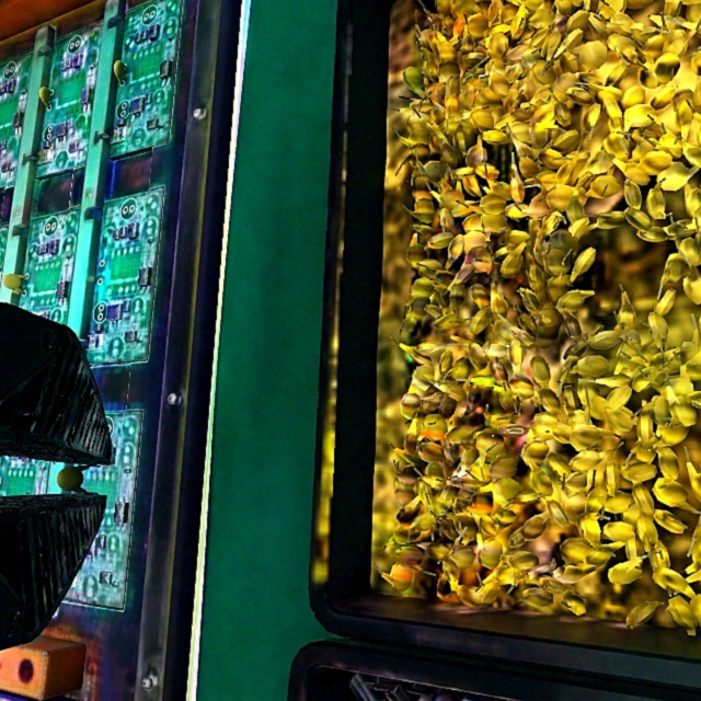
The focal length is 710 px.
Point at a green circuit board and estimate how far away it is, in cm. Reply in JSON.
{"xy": [111, 334], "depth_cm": 26.6}
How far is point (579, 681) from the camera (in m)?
0.131
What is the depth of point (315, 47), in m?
0.233
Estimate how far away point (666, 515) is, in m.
0.141
